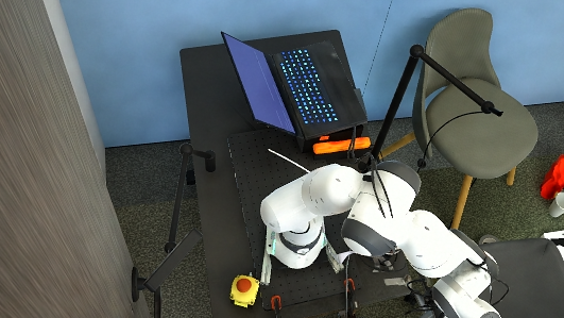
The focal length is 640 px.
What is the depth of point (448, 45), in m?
2.640
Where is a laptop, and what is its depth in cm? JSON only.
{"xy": [340, 110], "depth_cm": 211.4}
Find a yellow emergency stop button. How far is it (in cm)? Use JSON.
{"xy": [244, 287], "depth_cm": 179.3}
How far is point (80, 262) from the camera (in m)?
1.018
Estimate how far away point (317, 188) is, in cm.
142.5
